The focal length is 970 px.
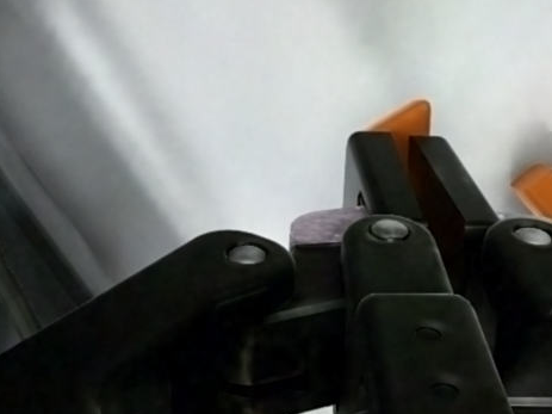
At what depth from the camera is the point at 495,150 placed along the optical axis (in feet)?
0.726

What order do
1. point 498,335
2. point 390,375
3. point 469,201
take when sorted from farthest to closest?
point 469,201
point 498,335
point 390,375

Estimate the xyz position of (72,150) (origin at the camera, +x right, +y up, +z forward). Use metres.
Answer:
(-0.045, 0.012, 0.214)

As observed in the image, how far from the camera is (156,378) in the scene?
0.103m

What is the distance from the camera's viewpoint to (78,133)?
214mm

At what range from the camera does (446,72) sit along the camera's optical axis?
0.218m

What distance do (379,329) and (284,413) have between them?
3.1 cm

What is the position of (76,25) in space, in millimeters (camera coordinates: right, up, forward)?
(-44, 40, 211)

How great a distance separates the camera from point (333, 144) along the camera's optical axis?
0.716 feet

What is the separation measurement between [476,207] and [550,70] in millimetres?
91

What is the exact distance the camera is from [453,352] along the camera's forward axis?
0.310ft

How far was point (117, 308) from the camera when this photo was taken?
10.6 cm

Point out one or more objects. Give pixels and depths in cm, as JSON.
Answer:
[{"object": "cable", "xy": [5, 283], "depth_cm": 17.2}]

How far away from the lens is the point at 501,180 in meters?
0.222

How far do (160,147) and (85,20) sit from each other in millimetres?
32

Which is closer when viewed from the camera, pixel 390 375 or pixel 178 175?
pixel 390 375

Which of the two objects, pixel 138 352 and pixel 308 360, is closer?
pixel 138 352

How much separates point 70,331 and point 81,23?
0.405 ft
